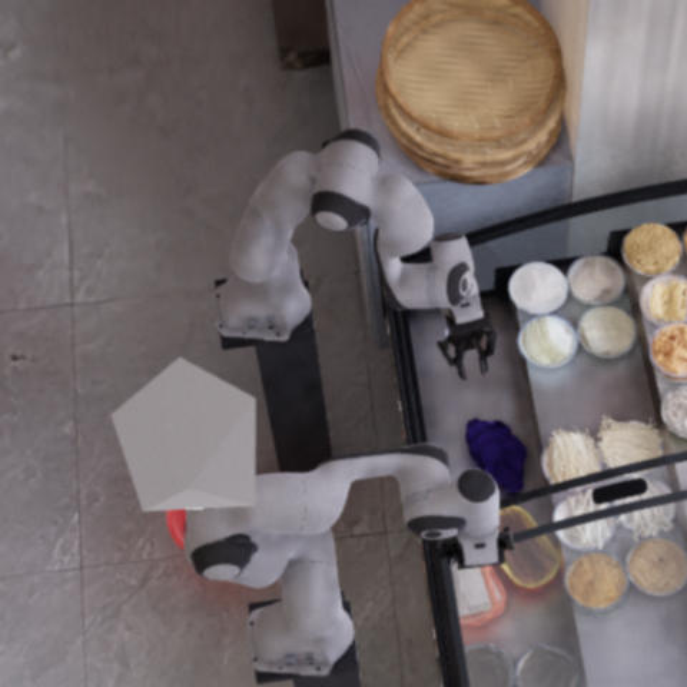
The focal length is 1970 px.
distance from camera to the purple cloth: 15 feet.
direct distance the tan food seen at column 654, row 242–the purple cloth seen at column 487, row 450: 2 feet.
